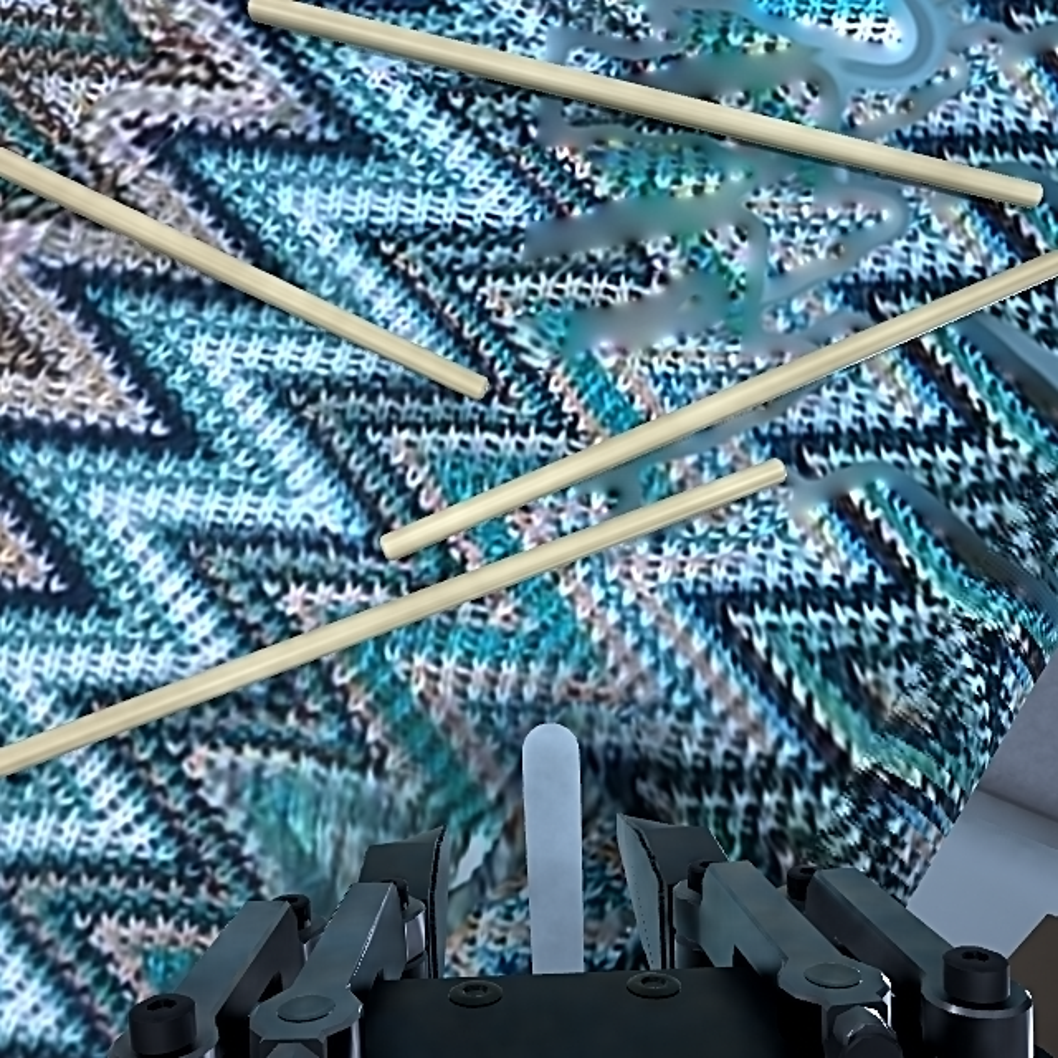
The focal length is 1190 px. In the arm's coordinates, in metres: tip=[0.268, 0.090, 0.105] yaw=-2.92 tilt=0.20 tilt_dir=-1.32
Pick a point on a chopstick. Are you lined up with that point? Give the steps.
Chopstick: pixel (333, 632)
Going straight down, the gripper lands at: (529, 816)
Offset right in the image: about -0.042 m
Offset up in the image: about 0.042 m
Image right, in the arm's axes = (cos(yaw), sin(yaw)) = (cos(-2.92), sin(-2.92)) = (-0.976, -0.220)
Image up, in the arm's axes = (-sin(yaw), cos(yaw)) = (0.220, -0.976)
Move = offset right * image right + offset up * image up = -0.042 * (-0.976, -0.220) + 0.042 * (0.220, -0.976) = (0.050, -0.032) m
Target = tip + move = (0.268, 0.090) + (0.050, -0.032) = (0.318, 0.058) m
Length of the move = sqrt(0.050^2 + (-0.032)^2) = 0.059 m
Lined up (within 0.02 m)? 0.059 >= 0.02, so no
